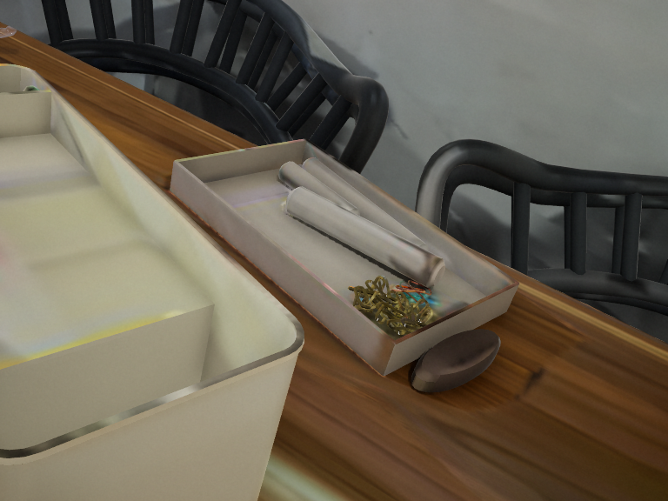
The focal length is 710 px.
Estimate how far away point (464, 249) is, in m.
0.457
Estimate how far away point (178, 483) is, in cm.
21.5
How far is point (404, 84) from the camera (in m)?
0.715
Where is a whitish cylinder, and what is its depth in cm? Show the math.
Pixel: (325, 219)
Edge pixels: (287, 196), (441, 276)
Size in pixels = √((441 - 287)² + (276 - 196)²) = 174 px
Actual size ≈ 11.5 cm
Depth = focal length × actual size / size in pixels = 710 × 11.5 / 174 = 46.9 cm
